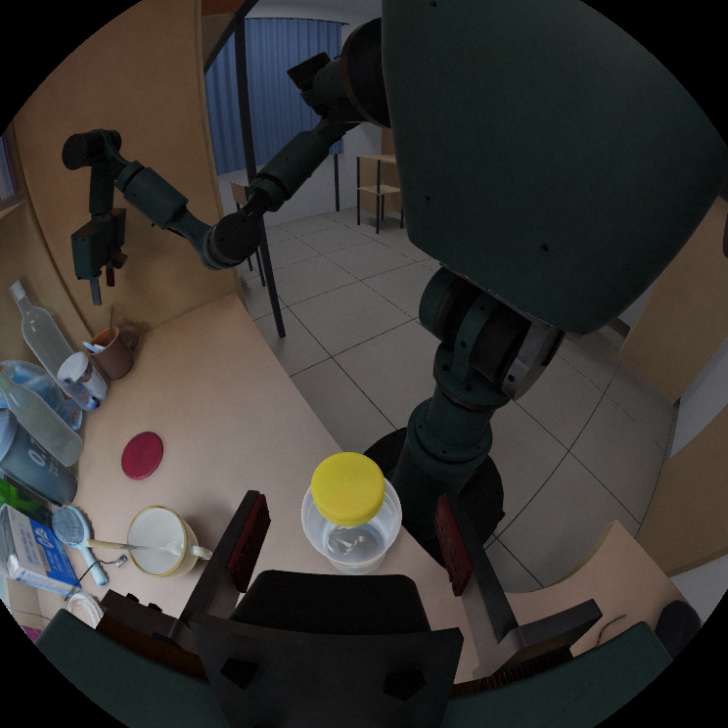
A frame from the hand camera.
20 centimeters — is the red round coaster seen at x=144, y=456 closer than that to the camera?
A. No
B. Yes
A

Depth of the grey shaker bottle seen at x=63, y=489 from the viewer?
A. 16.6 centimeters
B. 46.6 centimeters
C. 9.9 centimeters
D. 27.8 centimeters
D

How far back from the lens is the glass bottle seen at x=50, y=340?
A. 36.5 centimeters
B. 21.6 centimeters
C. 7.6 centimeters
D. 12.8 centimeters
A

Compare the depth of the spoon seen at x=172, y=548 and point x=510, y=206; which is closer to the camera?
A. point x=510, y=206
B. the spoon seen at x=172, y=548
A

how far apart the spoon seen at x=172, y=548 and the red round coaster seen at x=144, y=456
A. 52.6 centimeters
B. 18.3 centimeters
C. 31.0 centimeters
D. 10.8 centimeters
B

depth of point x=532, y=125
A. 6.0 centimeters
B. 11.9 centimeters
C. 23.5 centimeters
B

